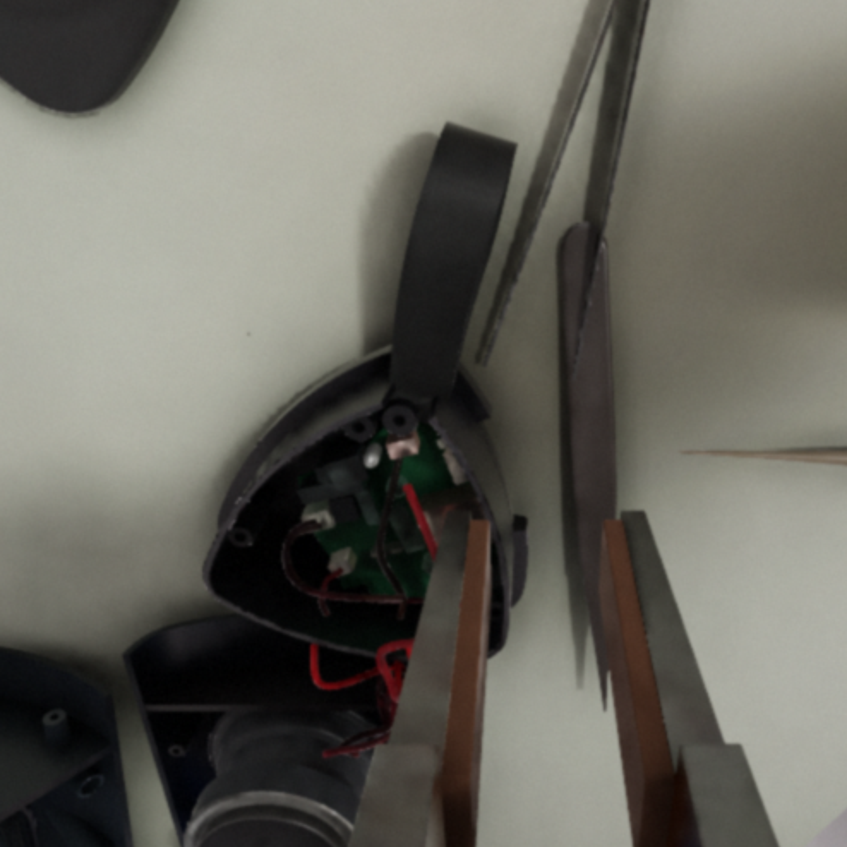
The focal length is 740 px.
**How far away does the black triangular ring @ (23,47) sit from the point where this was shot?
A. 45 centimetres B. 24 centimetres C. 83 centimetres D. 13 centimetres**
D. 13 centimetres

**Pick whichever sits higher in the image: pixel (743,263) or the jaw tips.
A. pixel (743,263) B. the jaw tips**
A. pixel (743,263)

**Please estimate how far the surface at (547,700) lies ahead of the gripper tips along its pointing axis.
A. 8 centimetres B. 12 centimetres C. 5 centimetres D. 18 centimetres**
C. 5 centimetres

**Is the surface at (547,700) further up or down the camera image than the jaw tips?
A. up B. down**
B. down

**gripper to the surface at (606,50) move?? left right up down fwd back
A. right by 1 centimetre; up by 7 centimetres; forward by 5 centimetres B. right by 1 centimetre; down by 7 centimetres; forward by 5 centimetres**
A. right by 1 centimetre; up by 7 centimetres; forward by 5 centimetres

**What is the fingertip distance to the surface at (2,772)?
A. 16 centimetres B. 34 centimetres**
A. 16 centimetres

